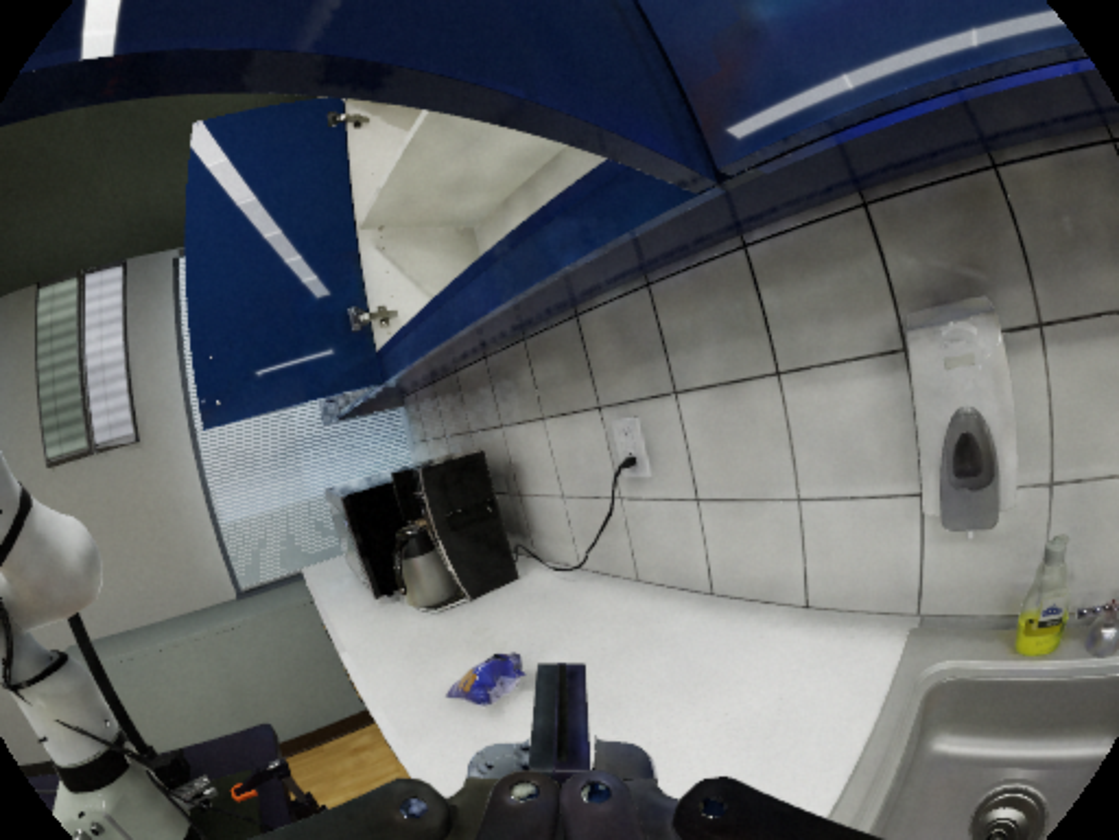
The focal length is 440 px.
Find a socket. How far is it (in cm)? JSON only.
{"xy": [634, 440], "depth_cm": 86.0}
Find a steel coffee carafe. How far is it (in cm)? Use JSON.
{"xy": [418, 563], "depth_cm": 103.5}
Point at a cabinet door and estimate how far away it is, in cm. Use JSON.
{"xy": [278, 162], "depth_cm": 81.0}
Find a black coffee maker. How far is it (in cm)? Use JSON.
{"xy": [420, 488], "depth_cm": 100.8}
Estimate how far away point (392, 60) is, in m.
0.11
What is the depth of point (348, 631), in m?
0.96
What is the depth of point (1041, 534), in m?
0.32
